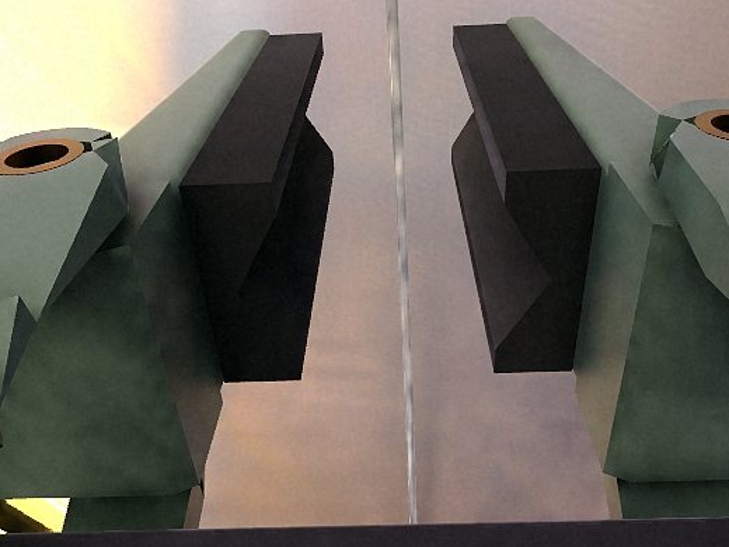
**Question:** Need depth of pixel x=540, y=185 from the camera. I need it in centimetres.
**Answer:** ~5.2 cm.

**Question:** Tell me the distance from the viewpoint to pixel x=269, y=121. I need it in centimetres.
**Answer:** ~6.4 cm.

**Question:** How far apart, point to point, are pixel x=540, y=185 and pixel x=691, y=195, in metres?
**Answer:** ~0.015 m.

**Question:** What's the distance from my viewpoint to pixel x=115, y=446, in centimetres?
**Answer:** ~5.2 cm.

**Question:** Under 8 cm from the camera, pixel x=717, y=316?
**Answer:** Yes.

